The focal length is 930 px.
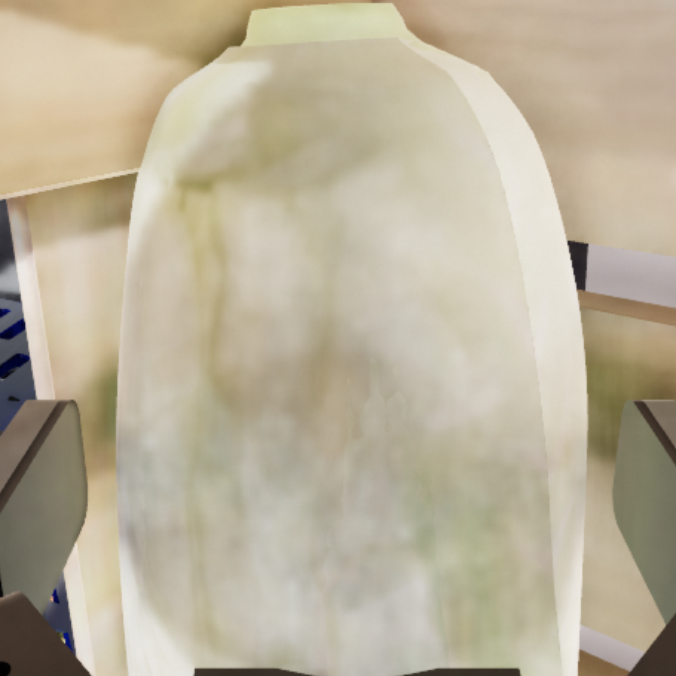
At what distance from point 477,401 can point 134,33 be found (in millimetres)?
68

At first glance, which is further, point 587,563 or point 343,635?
point 587,563

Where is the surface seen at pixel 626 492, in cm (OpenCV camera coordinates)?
(4.5, 2.4, 14.4)

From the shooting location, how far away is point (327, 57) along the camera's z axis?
117mm

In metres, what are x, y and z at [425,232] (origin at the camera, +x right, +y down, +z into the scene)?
(0.010, -0.012, 0.108)

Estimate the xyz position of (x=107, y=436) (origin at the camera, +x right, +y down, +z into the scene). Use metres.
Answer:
(-0.043, 0.018, 0.172)

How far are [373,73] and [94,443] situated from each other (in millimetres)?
91

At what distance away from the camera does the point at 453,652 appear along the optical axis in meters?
0.12

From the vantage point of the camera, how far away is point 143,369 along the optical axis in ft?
0.42

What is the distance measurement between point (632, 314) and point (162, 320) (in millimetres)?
78

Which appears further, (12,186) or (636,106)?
(636,106)

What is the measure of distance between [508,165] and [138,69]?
5.3 cm

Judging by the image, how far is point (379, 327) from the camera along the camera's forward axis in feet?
0.35

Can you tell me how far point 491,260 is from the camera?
4.34 inches

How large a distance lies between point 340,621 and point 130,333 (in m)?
0.05

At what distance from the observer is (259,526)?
0.385ft

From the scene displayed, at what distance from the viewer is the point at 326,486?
11.3cm

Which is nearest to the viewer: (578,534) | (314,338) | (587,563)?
(314,338)

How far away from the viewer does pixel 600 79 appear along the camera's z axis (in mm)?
143

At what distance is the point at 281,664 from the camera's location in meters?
0.12

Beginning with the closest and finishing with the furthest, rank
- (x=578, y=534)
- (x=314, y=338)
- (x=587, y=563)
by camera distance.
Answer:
1. (x=314, y=338)
2. (x=578, y=534)
3. (x=587, y=563)

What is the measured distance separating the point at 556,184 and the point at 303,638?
0.08 m
